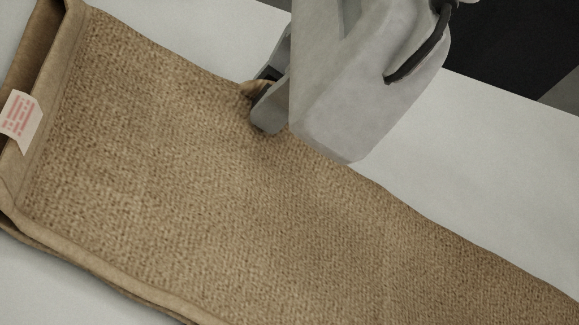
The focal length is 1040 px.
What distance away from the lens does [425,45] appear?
1.370 ft

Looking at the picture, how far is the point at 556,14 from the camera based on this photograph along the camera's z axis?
1.158 m

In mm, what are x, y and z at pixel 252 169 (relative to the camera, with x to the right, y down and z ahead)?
(-19, 4, 522)

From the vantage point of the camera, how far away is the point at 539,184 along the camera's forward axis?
0.755m

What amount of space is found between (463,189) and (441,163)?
2.2cm

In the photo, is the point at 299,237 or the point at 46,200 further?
the point at 299,237

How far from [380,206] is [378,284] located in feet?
0.186

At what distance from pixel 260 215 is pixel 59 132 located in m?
0.108

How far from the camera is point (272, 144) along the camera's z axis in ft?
1.793

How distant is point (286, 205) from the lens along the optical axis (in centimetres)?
52.4

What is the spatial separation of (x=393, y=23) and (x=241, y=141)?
0.434 feet

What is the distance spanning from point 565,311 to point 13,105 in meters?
0.359

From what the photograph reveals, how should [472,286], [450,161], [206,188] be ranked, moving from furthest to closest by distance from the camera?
[450,161] > [472,286] > [206,188]

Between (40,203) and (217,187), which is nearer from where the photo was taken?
(40,203)

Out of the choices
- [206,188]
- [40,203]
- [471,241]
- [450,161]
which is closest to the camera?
[40,203]

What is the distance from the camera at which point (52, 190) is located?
42.6 centimetres

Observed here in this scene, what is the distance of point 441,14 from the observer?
419 mm

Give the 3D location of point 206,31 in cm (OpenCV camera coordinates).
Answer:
(-4.7, -7.5, 59.7)

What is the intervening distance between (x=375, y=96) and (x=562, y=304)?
0.822 feet

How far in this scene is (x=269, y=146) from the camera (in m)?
0.544

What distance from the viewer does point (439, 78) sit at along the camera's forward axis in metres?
0.760

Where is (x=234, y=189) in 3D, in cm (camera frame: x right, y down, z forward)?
(-2.6, 1.3, 50.1)
